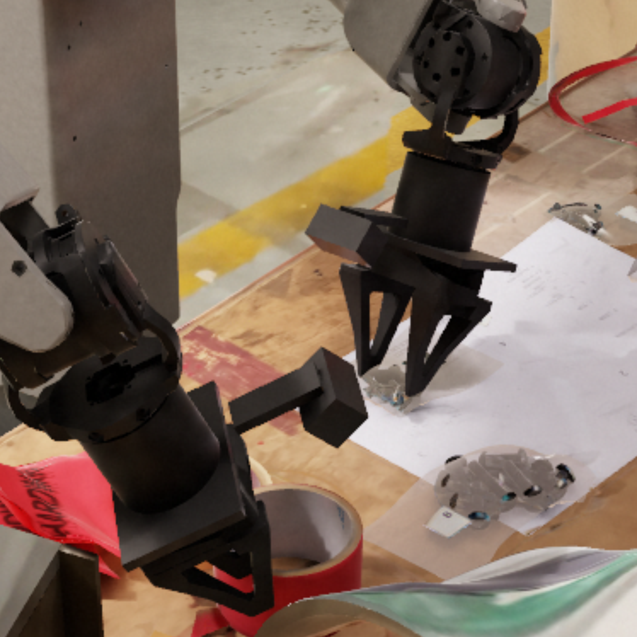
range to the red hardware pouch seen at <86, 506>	1.4m
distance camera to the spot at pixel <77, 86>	1.7m
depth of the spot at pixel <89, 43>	1.7m
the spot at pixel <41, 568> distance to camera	1.2m
